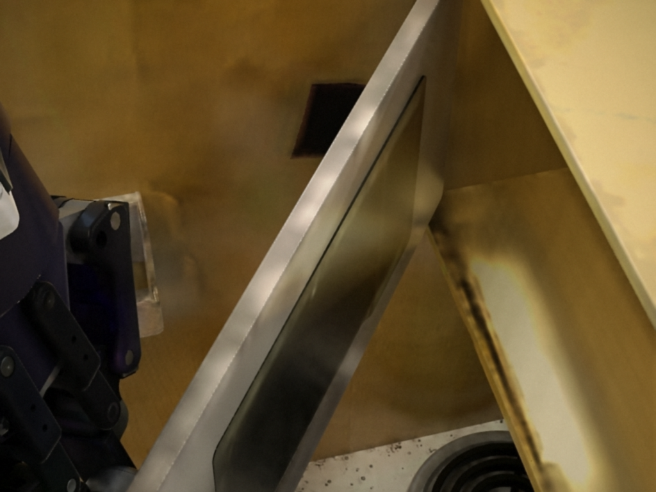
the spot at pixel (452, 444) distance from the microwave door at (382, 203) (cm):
34.9
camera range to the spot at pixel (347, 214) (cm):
51.3
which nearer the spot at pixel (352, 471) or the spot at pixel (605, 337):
spot at pixel (605, 337)
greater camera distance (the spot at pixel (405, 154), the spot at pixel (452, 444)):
spot at pixel (452, 444)
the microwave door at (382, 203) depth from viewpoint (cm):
56.5
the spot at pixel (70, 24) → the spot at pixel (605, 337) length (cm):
29.1
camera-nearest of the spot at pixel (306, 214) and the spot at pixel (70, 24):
spot at pixel (306, 214)
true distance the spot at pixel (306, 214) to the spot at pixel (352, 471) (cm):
43.1
